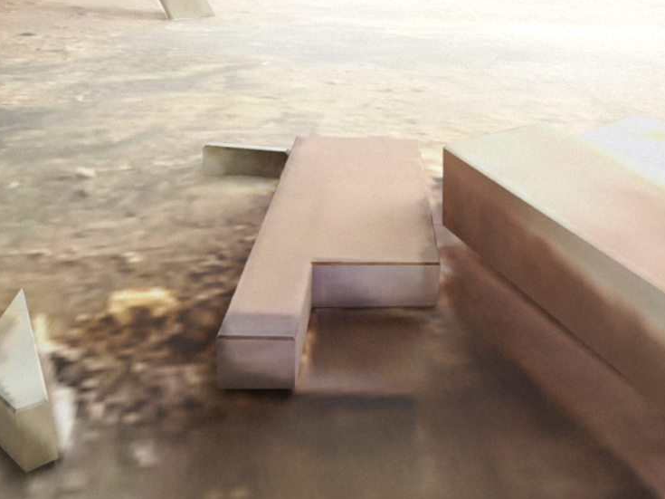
<question>Tell me which of the pointed wooden offcut at pixel (14, 373) and pixel (312, 164) sits nearer to the lens.
(A) the pointed wooden offcut at pixel (14, 373)
(B) pixel (312, 164)</question>
<answer>(A) the pointed wooden offcut at pixel (14, 373)</answer>
<question>What distance separates pixel (403, 176) from the camera?
(A) 0.650 meters
(B) 0.315 meters
(C) 0.453 meters</question>
<answer>(C) 0.453 meters</answer>
<question>Where along the depth axis is pixel (222, 380), counting from the camera?
(A) 0.546 meters
(B) 0.988 meters
(C) 1.788 meters
(D) 0.302 meters</question>
<answer>(D) 0.302 meters</answer>
